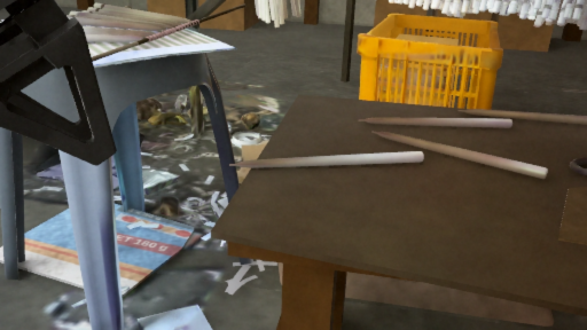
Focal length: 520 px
Q: Compute the depth of the thin white stick at (408, 156) in camera coordinates.
A: Roughly 551 mm
Q: Compute the depth of the yellow plastic crate at (477, 99) in camera coordinates.
A: Roughly 1162 mm
Q: Compute the depth of pixel (448, 123) in camera coordinates.
A: Roughly 665 mm
Q: Compute the depth of pixel (72, 284) in camera coordinates.
A: Roughly 894 mm
Q: Compute the depth of pixel (148, 258) in camera coordinates.
A: Roughly 958 mm
